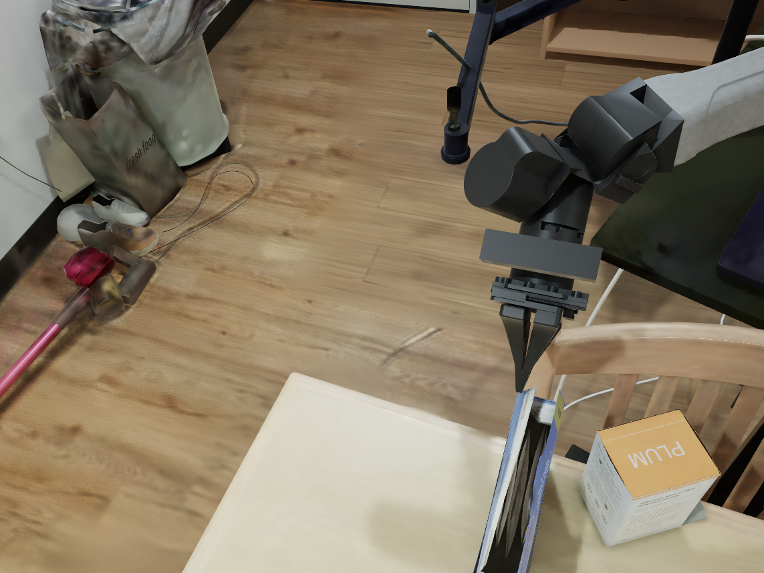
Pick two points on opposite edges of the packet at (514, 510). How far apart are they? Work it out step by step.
True span ≈ 12.7 cm
Edges: (505, 554), (530, 437)
Span in pixels = √((530 - 505)² + (554 - 437)²) = 120 px
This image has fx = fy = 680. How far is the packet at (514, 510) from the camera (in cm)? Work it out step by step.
Distance from the camera = focal length · true span / span in pixels = 680 · 12.7 / 120 = 72.0 cm
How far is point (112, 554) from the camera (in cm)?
155.1
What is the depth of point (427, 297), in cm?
191.4
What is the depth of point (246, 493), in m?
0.803
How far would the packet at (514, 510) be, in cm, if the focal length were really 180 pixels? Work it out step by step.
Distance from the camera = focal length · true span / span in pixels = 180 · 12.7 / 120 = 19.1 cm
